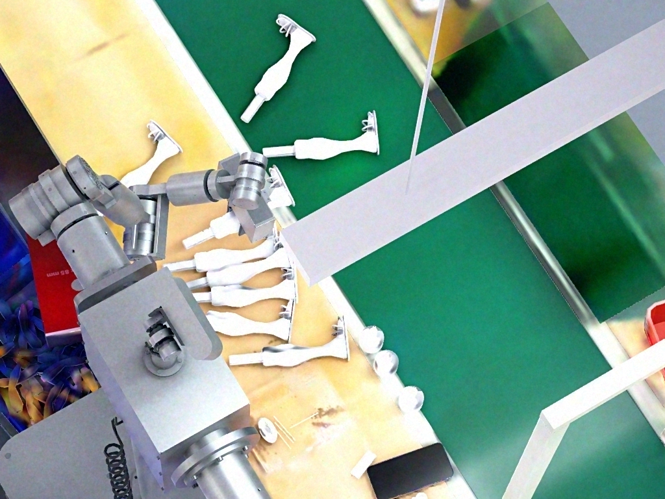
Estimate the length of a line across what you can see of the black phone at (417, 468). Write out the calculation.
True size ≈ 15.8 cm
Opposite edges: (371, 485), (448, 458)
Size in the image = sqrt((448 - 371)^2 + (485 - 458)^2) = 82 px
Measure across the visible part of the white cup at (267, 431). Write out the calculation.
True size ≈ 5.2 cm
Opposite edges: (261, 417), (273, 442)
Size in the image = sqrt((273 - 261)^2 + (442 - 417)^2) = 28 px
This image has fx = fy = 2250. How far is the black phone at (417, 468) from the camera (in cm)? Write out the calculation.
Distance from the camera = focal length * true size / size in the image = 2250 * 15.8 / 82 = 433.5 cm
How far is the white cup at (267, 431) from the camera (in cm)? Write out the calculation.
Distance from the camera = focal length * true size / size in the image = 2250 * 5.2 / 28 = 417.9 cm
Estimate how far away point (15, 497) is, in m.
4.637
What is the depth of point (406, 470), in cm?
431.6
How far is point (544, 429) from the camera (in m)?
3.451
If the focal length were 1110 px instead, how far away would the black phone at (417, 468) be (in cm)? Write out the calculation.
Distance from the camera = focal length * true size / size in the image = 1110 * 15.8 / 82 = 213.9 cm
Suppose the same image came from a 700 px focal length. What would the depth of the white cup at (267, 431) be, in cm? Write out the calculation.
Distance from the camera = focal length * true size / size in the image = 700 * 5.2 / 28 = 130.0 cm
